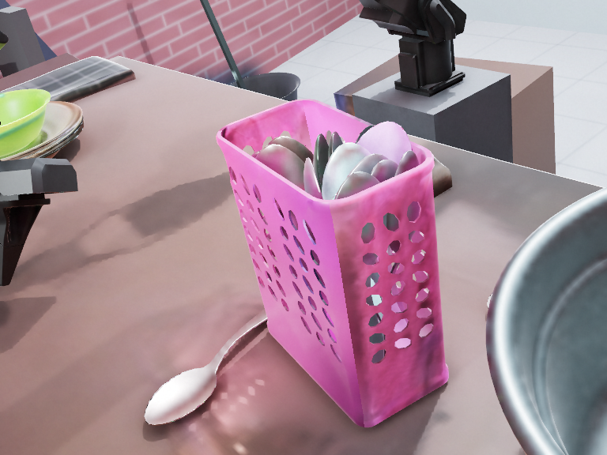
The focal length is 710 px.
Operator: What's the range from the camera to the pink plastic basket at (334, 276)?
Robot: 363 millimeters
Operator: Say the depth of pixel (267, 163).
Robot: 402 millimeters
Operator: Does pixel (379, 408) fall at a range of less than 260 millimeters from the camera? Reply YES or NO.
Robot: NO
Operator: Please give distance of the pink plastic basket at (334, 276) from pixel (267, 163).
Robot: 81 millimeters
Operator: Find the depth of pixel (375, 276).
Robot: 396 millimeters
